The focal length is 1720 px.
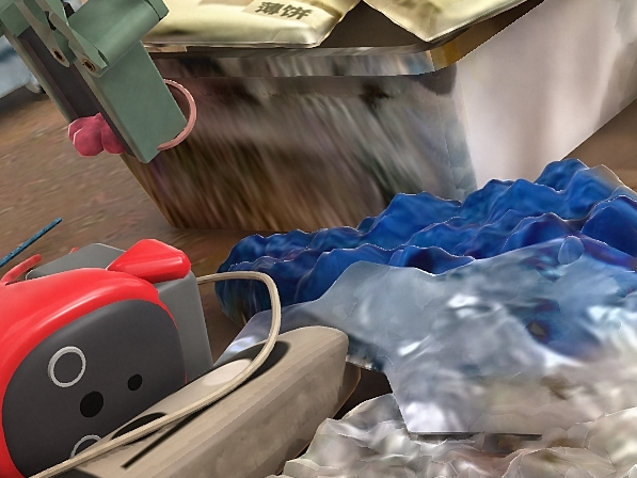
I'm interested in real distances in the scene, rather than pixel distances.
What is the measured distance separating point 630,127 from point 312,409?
25.5 cm

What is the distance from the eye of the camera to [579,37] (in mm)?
707

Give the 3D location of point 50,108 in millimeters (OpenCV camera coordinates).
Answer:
(-157, -76, 1004)

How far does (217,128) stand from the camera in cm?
70.8

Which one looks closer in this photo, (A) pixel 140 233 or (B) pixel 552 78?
(B) pixel 552 78

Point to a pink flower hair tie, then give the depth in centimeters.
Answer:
(96, 128), 62.4 centimeters

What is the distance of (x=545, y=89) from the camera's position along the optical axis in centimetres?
69.5

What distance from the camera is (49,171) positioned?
895mm

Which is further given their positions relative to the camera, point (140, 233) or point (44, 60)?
point (140, 233)

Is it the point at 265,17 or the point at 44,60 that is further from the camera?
the point at 265,17

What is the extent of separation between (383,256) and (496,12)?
0.324 feet

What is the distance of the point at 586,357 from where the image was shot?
51.9 cm

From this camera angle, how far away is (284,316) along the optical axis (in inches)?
23.07

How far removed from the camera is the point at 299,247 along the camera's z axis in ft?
2.141

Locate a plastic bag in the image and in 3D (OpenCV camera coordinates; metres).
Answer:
(468, 375), at (0.046, 0.041, 0.523)

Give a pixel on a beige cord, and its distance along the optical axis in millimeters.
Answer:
[271, 288], 592 millimeters

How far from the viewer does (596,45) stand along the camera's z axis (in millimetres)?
721

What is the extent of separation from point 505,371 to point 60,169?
0.424 m

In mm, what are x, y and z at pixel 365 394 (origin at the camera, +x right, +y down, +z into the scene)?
(16, 52, 579)

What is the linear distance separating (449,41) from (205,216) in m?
0.172
